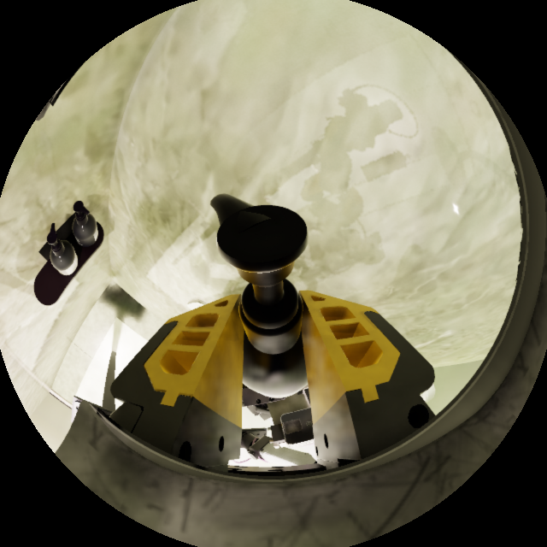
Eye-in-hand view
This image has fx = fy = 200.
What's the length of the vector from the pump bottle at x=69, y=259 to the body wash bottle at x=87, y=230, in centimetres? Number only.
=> 7.8
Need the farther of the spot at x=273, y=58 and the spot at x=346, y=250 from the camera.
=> spot at x=346, y=250
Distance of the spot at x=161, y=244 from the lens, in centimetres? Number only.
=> 47.1
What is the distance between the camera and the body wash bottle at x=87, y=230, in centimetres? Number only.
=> 29.0
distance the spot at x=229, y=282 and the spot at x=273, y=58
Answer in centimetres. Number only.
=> 46.2
